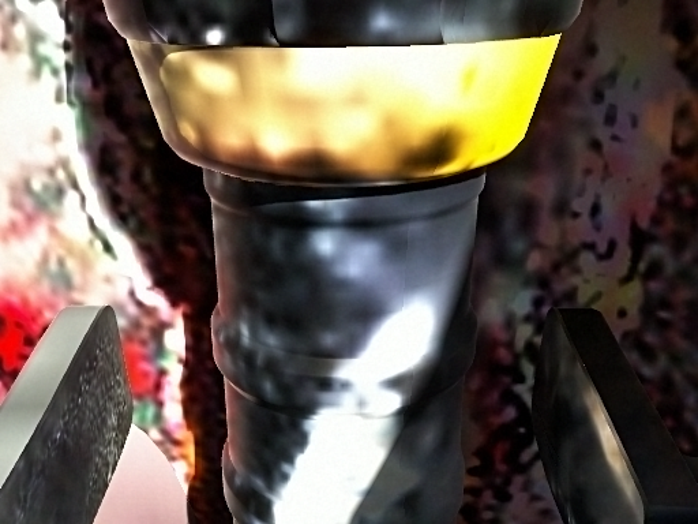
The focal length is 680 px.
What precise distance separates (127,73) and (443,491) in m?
0.09

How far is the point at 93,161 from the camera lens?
0.12 metres

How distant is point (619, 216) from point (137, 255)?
94 mm

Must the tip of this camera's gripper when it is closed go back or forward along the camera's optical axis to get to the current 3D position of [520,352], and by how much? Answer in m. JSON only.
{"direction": "forward", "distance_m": 0.027}

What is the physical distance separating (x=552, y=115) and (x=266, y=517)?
0.09 meters

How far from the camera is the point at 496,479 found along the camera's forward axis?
0.14 m

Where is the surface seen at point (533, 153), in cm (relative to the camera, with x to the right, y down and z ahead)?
(3.6, -2.1, 13.4)

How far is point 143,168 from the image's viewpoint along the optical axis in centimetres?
12.4

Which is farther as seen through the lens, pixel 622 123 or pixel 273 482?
pixel 622 123

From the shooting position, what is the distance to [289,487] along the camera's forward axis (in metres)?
0.11

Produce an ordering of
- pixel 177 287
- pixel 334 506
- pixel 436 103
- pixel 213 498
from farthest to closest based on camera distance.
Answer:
pixel 213 498, pixel 177 287, pixel 334 506, pixel 436 103

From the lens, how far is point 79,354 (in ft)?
0.28

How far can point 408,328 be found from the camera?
0.10 metres

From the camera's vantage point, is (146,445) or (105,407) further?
(146,445)

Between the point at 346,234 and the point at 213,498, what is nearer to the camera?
the point at 346,234

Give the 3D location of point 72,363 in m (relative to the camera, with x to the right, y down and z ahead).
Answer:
(-0.034, 0.012, 0.083)

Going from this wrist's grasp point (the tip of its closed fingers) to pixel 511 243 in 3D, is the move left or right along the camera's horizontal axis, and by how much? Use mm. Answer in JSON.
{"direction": "right", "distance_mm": 34}

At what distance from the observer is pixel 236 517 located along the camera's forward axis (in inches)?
4.56

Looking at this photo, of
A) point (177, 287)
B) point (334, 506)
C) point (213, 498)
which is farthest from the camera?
point (213, 498)

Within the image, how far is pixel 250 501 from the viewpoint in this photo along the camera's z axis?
11.1 cm

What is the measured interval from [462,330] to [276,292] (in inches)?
1.20

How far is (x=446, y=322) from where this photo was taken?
0.330 ft

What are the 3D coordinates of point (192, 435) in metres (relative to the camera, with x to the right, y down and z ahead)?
(-0.033, 0.037, 0.144)

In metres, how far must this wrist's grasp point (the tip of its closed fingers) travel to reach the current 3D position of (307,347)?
0.01

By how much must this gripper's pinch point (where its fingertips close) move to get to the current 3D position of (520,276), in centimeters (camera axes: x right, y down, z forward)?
(3.6, -0.9, 2.6)

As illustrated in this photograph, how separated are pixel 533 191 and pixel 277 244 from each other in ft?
0.21
